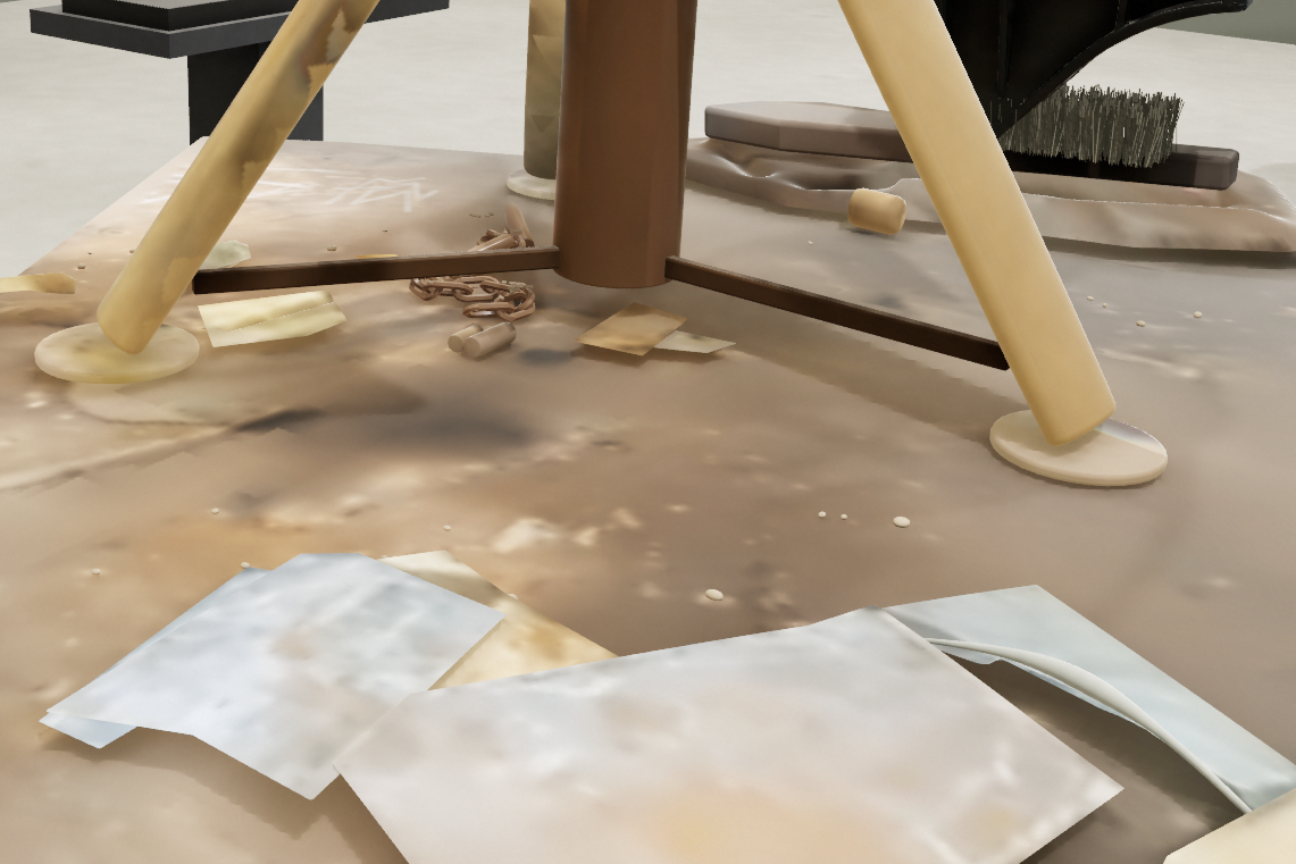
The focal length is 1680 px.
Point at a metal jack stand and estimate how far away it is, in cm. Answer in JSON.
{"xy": [643, 11], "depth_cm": 44.6}
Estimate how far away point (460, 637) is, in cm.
29.8
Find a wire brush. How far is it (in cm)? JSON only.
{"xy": [1063, 143], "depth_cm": 58.8}
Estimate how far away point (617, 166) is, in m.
0.460
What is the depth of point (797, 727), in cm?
27.6
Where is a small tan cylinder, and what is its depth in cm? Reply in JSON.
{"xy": [886, 207], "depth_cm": 58.4}
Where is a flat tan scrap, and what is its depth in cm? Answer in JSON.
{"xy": [642, 335], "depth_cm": 46.8}
